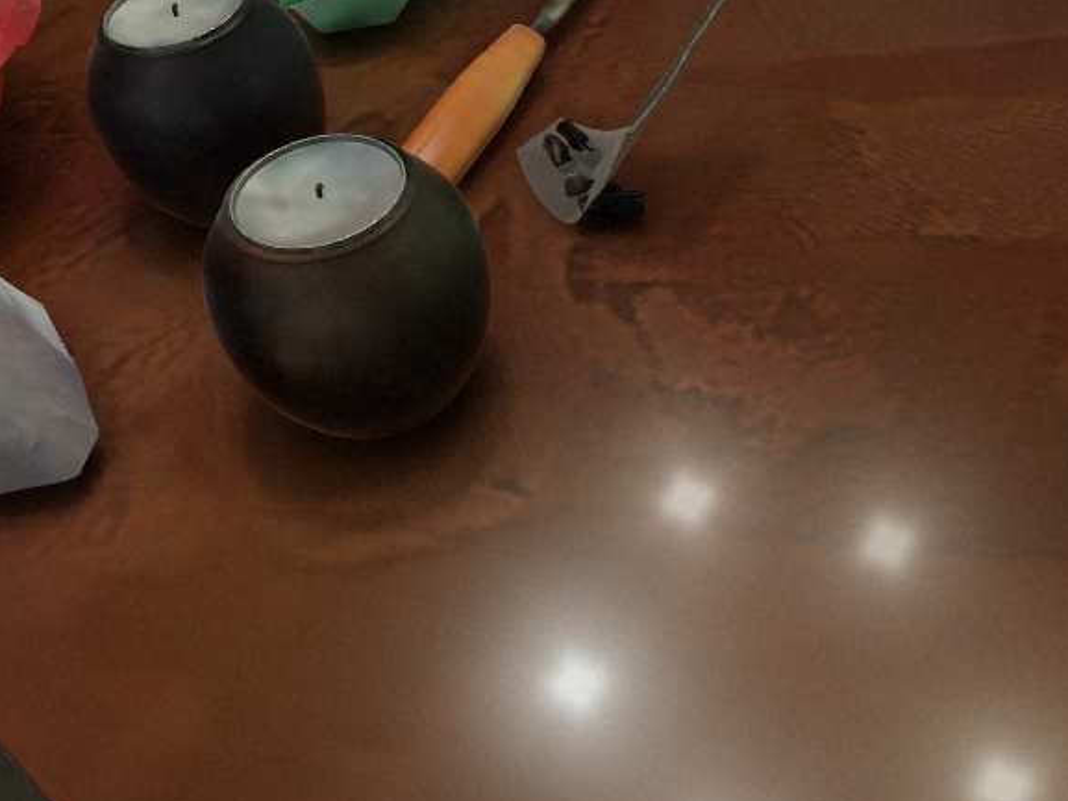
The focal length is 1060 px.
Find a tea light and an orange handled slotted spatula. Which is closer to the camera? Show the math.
Tea light: pixel (315, 211), depth ≈ 23.0 cm
Orange handled slotted spatula: pixel (502, 73), depth ≈ 33.3 cm
Comparison: 23.0 < 33.3
Answer: tea light
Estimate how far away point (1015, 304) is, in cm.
26.7
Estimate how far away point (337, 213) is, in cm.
22.9
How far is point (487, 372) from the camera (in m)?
0.27
